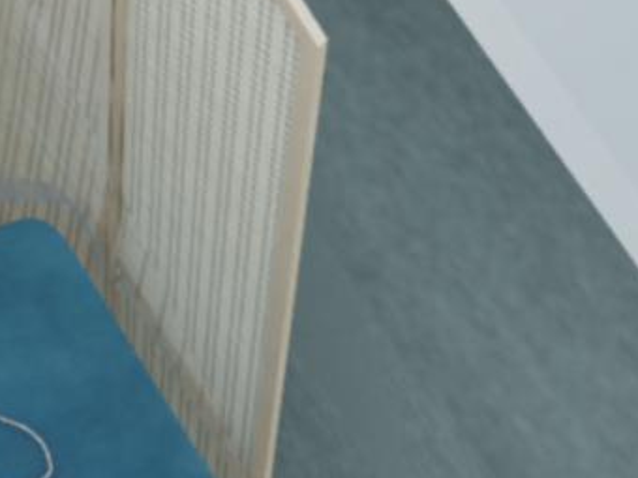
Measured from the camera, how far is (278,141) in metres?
3.281

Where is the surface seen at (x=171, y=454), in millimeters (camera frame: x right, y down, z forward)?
(-214, 314, 3845)

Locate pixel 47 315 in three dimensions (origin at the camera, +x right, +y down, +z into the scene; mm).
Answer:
(-403, 114, 3924)

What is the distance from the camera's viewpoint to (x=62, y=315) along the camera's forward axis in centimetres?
393.0

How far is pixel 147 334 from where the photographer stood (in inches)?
162.15

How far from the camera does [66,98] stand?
13.084ft

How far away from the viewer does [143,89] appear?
144.72 inches

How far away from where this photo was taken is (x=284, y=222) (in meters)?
3.351

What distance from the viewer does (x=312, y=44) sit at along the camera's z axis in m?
3.044

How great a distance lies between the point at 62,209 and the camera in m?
4.222

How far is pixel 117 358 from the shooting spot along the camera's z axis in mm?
3910
